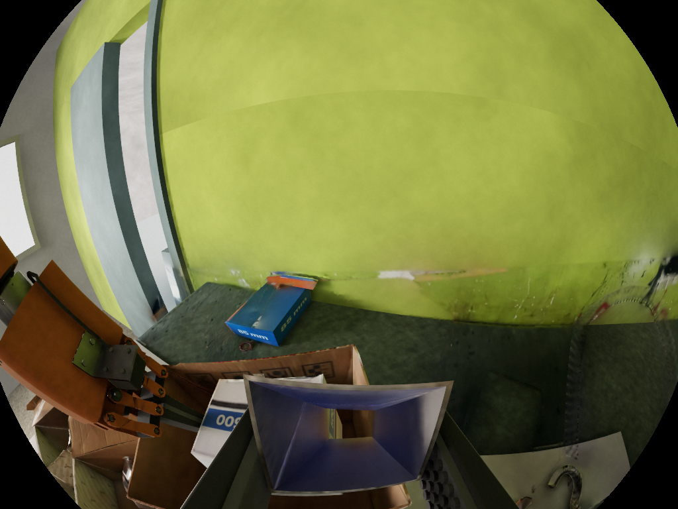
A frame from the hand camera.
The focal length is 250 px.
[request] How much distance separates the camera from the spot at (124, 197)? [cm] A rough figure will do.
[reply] Approximately 98 cm.
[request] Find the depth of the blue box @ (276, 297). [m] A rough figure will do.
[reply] Approximately 0.71 m.
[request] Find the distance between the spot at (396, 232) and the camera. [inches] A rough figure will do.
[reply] I'd say 25 in.
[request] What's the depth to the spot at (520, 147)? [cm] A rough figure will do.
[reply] Around 44 cm.
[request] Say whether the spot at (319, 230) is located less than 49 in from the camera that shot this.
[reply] Yes
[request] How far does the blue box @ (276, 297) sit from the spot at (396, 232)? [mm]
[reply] My estimate is 386 mm.
